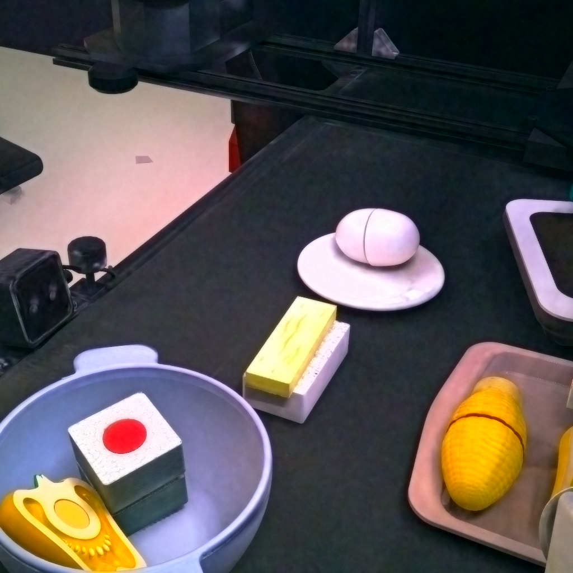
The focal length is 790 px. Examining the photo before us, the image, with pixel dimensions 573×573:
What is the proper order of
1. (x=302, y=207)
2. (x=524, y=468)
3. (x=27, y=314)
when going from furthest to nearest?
(x=302, y=207) → (x=27, y=314) → (x=524, y=468)

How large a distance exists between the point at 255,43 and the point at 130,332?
55.1cm

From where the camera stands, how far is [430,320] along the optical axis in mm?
510

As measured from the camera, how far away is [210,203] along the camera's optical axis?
0.64m

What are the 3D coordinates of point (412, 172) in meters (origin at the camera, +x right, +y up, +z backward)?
(0.111, 0.100, -0.697)

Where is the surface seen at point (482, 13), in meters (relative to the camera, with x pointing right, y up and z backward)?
(0.217, 0.301, -0.872)

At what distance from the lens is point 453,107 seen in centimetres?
83.9

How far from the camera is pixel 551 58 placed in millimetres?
884

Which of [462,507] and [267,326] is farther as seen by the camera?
[267,326]

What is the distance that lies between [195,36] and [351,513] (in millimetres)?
642

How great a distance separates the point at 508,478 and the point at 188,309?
234mm

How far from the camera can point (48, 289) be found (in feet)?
1.54

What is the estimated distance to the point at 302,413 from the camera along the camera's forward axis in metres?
0.42

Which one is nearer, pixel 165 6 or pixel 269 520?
pixel 269 520

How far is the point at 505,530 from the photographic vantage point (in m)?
0.37

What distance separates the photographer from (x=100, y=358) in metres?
0.38

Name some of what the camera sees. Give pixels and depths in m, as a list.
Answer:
- yellow rectangular block [304,334]: 0.439 m
